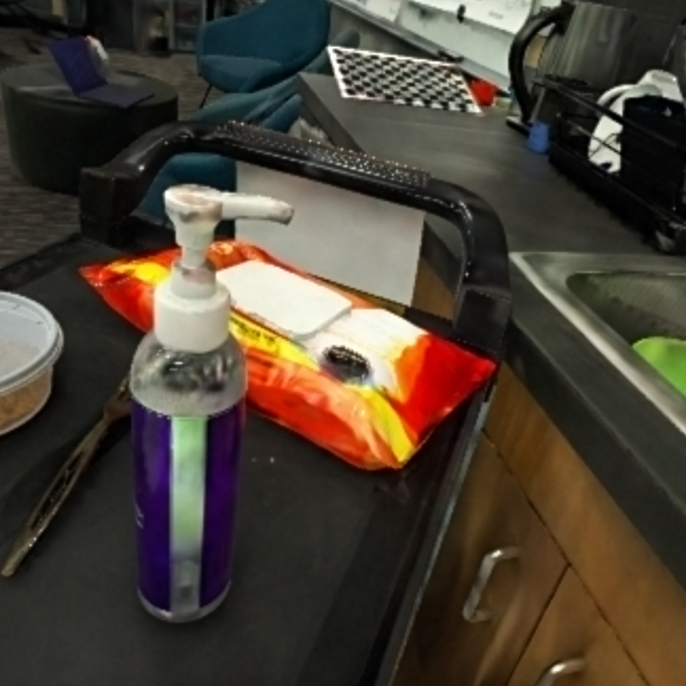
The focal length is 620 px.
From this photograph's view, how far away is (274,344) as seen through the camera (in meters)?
0.444

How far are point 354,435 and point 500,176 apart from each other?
0.628m

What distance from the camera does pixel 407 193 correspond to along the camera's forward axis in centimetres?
57.4

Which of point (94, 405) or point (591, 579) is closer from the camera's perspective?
point (94, 405)

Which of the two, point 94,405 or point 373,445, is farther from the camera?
point 94,405

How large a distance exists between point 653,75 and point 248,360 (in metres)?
0.806

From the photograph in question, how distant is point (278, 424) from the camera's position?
1.432 ft

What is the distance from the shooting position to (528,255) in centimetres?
64.9

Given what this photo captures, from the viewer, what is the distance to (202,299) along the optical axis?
0.223 metres

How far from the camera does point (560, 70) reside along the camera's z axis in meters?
1.077

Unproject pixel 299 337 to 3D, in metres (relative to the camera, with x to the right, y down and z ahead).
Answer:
(-0.031, -0.005, 0.451)

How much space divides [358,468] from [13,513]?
0.201m

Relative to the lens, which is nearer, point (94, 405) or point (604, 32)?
point (94, 405)

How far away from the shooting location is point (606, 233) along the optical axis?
0.757m

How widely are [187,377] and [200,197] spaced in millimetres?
65

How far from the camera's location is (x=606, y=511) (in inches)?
18.30

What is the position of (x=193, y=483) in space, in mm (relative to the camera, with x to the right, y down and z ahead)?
(-60, 56, 254)
